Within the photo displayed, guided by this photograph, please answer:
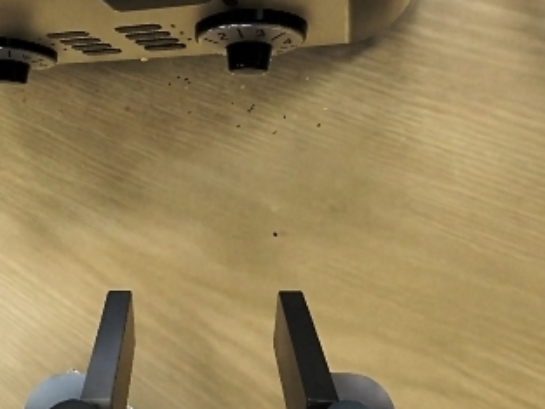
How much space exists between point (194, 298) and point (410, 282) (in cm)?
11.8

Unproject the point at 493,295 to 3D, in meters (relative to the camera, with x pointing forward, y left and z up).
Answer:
(0.235, -0.100, -0.042)

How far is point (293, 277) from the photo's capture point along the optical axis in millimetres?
249

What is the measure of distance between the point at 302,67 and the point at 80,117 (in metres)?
0.146

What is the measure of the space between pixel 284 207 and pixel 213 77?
88 mm

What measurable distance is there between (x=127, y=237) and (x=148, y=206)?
0.083ft

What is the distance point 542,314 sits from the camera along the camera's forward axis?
23.3cm

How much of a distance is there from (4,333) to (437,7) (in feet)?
1.113

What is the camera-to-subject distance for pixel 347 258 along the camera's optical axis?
0.801 ft

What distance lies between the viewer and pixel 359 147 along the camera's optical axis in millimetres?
239

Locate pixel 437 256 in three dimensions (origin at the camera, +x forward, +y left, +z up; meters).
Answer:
(0.237, -0.077, -0.024)

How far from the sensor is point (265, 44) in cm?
18.9

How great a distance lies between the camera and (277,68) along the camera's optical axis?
24.3cm

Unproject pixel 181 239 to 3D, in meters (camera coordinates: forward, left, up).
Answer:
(0.258, 0.059, -0.021)

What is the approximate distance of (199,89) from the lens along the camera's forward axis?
25.1 centimetres

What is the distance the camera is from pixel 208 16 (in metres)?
0.176

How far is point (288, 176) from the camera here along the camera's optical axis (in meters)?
0.246
